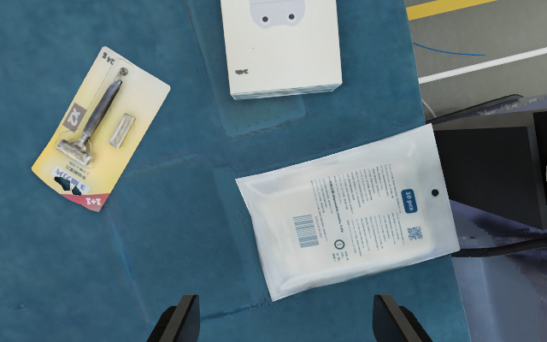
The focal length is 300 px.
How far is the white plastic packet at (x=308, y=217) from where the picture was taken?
37.6 cm
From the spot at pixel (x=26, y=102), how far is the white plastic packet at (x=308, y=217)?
36.8 cm
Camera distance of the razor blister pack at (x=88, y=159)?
35.4 cm
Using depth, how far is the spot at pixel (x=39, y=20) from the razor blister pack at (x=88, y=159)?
17.2 cm
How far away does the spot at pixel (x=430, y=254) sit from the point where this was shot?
38.9 cm
